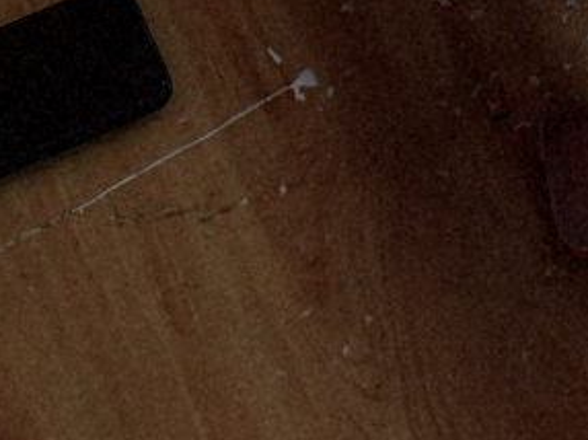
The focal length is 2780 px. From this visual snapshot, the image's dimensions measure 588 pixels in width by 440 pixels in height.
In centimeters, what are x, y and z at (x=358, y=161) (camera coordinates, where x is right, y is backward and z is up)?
(3.0, -131.0, 2.8)

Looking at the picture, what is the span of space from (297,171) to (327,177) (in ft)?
0.050

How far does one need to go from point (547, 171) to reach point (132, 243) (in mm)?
197

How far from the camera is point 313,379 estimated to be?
1266mm

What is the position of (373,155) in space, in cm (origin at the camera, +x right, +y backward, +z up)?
(3.7, -131.0, 3.1)

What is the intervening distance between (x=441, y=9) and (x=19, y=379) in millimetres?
268

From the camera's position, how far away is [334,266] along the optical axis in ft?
4.228

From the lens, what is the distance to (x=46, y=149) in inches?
52.01

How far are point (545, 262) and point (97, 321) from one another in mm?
209

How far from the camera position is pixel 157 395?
127.3cm

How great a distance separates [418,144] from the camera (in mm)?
1309

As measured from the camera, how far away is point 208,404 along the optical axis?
1.268m

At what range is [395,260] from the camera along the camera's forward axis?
1.285m

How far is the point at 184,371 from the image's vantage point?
1.277 meters

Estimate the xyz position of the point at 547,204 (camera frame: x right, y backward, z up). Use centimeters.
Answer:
(11.8, -128.6, 0.7)

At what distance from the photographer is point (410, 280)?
4.199 ft

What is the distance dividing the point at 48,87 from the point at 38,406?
15.9cm
